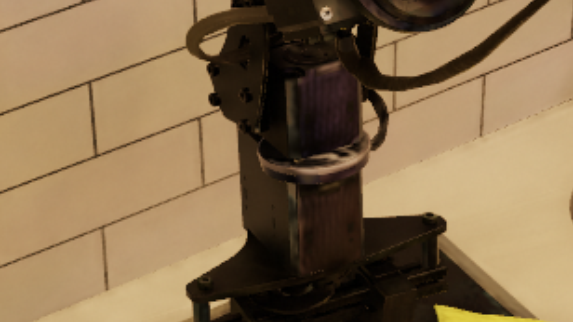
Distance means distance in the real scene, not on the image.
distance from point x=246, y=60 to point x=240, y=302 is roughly 9.7 cm
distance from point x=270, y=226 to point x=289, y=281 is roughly 2.2 cm
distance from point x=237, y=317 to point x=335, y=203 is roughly 5.7 cm
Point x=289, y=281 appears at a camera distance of 70.8 cm.
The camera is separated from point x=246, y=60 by 67.2 cm.
